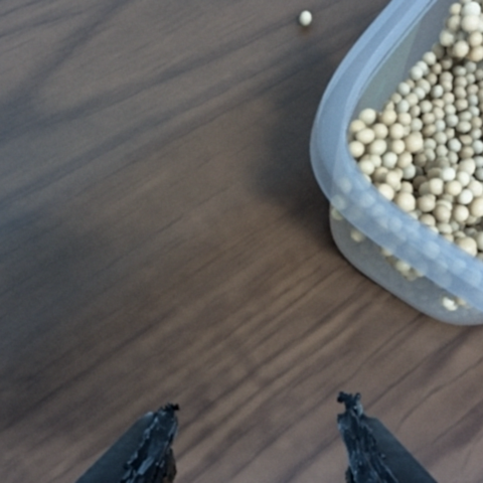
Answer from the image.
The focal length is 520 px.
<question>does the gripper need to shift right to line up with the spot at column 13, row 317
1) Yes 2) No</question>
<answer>2) No</answer>
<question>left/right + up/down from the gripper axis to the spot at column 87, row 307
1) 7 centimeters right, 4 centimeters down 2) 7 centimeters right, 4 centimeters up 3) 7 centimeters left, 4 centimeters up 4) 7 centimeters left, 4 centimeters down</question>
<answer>4) 7 centimeters left, 4 centimeters down</answer>
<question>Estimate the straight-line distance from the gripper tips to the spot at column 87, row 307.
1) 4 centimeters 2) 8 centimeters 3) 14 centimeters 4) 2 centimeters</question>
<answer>3) 14 centimeters</answer>
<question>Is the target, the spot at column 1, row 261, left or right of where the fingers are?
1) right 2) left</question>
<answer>2) left</answer>
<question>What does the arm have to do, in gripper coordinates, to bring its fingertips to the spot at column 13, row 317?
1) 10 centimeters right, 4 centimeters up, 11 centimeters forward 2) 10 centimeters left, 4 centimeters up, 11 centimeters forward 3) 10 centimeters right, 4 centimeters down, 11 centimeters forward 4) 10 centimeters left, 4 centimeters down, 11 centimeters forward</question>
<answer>4) 10 centimeters left, 4 centimeters down, 11 centimeters forward</answer>
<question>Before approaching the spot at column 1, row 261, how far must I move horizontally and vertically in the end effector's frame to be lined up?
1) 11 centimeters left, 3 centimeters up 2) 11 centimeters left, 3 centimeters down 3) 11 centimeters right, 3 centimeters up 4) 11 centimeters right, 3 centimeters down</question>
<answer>2) 11 centimeters left, 3 centimeters down</answer>
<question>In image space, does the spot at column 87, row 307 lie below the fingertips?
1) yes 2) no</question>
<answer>2) no</answer>
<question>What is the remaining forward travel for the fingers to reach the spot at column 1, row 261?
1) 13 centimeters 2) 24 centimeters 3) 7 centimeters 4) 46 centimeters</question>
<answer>1) 13 centimeters</answer>
